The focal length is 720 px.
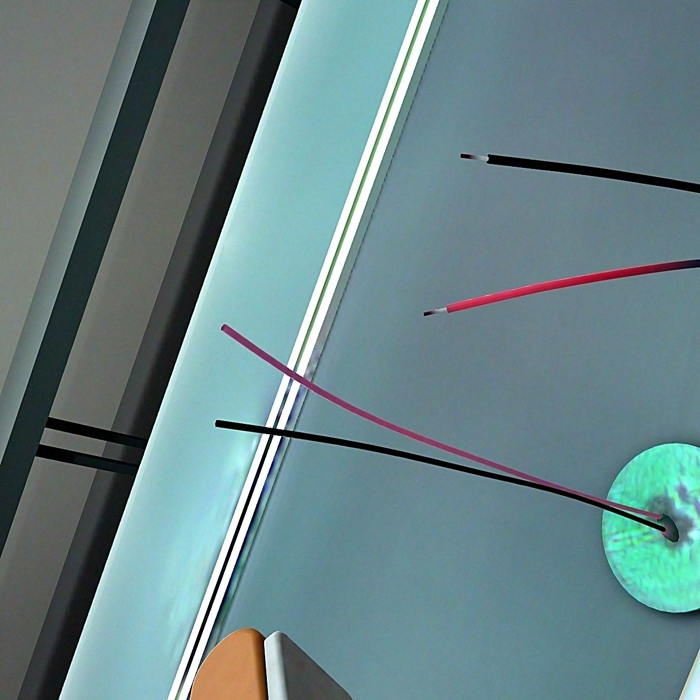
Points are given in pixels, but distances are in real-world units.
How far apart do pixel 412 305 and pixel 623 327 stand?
0.174m

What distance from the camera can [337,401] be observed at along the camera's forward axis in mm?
186

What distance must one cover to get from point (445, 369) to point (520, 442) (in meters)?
0.081

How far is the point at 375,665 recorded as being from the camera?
1.290 ft

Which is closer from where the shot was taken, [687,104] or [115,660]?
[687,104]

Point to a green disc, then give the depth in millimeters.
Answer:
[644,566], 264 millimeters

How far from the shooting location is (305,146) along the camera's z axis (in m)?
0.716

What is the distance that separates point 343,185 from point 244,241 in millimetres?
224

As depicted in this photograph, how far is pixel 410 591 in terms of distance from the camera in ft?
1.262

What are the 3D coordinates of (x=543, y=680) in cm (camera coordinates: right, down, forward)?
(7.9, 13.5, 29.5)

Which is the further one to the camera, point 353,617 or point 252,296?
point 252,296

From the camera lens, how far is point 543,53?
42.0cm

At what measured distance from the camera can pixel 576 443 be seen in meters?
0.316

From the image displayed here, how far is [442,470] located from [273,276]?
35.2 cm

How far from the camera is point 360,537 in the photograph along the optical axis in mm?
441

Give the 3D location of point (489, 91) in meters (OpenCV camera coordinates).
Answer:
(0.088, -0.164, 0.459)

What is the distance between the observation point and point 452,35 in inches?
20.60

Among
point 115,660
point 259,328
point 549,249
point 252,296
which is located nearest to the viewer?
point 549,249
